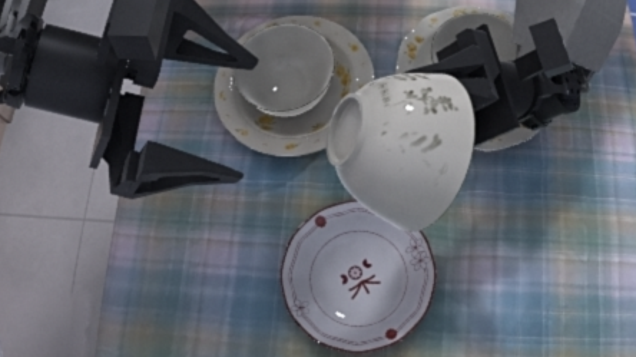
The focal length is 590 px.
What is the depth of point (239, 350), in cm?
71.2
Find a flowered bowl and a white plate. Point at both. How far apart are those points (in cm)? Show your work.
Flowered bowl: pixel (386, 152), depth ≈ 40.9 cm
White plate: pixel (368, 261), depth ≈ 72.0 cm
Offset across the image ≈ 9.9 cm
Depth offset = 72.0 − 40.9 = 31.1 cm
Straight-line distance = √(offset across the image² + depth offset²) = √(9.9² + 31.1²) = 32.6 cm
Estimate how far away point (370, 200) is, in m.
0.439
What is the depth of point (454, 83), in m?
0.432
